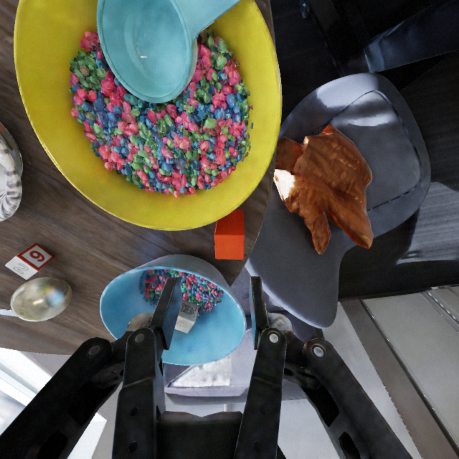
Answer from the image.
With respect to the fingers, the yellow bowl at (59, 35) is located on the left.
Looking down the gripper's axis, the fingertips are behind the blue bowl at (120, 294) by 0.082 metres.
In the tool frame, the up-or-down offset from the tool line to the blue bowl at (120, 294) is 0.097 metres down.
